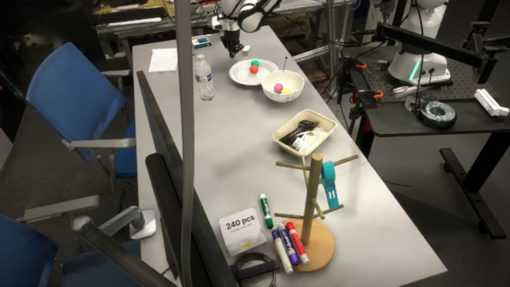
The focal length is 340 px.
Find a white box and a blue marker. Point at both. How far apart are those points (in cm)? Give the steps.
White box: pixel (233, 235), depth ≈ 90.4 cm
Blue marker: pixel (291, 253), depth ≈ 87.0 cm
Gap in the image plane ≈ 15.5 cm
Depth gap = 90.4 − 87.0 = 3.4 cm
Straight-line distance = √(gap in the image plane² + depth gap²) = √(15.5² + 3.4²) = 15.9 cm
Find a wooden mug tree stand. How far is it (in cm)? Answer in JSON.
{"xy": [307, 228], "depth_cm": 84.6}
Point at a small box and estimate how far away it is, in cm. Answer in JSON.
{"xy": [195, 42], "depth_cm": 175.6}
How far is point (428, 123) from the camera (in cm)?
113.9
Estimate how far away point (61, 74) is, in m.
1.450
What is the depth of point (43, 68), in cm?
136.2
